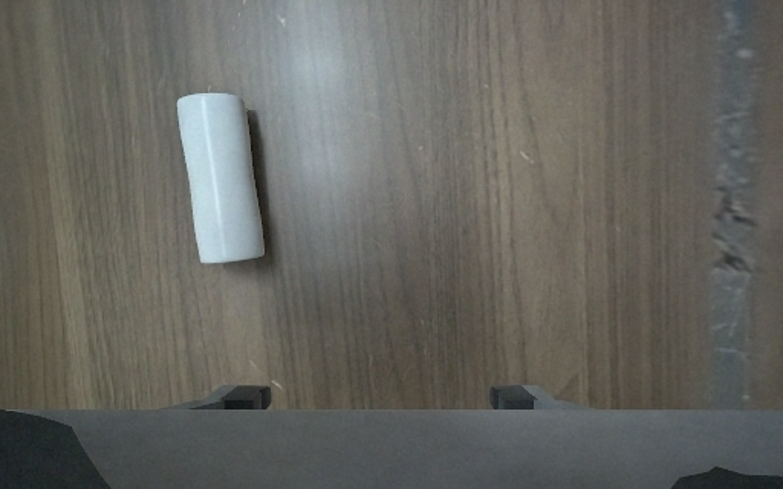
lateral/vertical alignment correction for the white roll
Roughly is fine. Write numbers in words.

Seven centimetres to the left, ten centimetres up

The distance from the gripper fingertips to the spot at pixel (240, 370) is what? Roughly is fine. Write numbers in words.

Thirteen centimetres

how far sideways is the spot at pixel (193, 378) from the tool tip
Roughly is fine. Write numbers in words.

Eleven centimetres to the left

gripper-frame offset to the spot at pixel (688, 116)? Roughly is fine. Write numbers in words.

Sixteen centimetres to the right, twelve centimetres up, seven centimetres forward

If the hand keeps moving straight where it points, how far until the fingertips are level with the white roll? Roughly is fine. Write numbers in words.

Six centimetres

